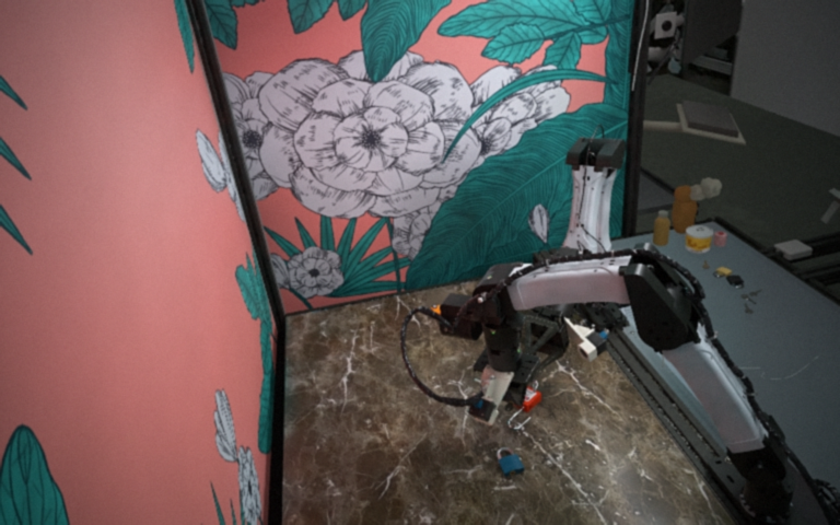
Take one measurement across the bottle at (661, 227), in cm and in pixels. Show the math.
Actual span ≈ 10.1 cm
Edges: (660, 246), (663, 210)
Span in the image = √((663 − 660)² + (246 − 210)²) = 36 px
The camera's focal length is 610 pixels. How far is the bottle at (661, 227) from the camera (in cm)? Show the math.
Depth = focal length × actual span ÷ span in the image = 610 × 10.1 ÷ 36 = 171.1 cm
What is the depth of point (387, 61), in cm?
141.2
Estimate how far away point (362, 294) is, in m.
1.696
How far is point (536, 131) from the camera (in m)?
1.565
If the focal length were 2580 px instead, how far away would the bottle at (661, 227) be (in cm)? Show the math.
Depth = focal length × actual span ÷ span in the image = 2580 × 10.1 ÷ 36 = 723.8 cm
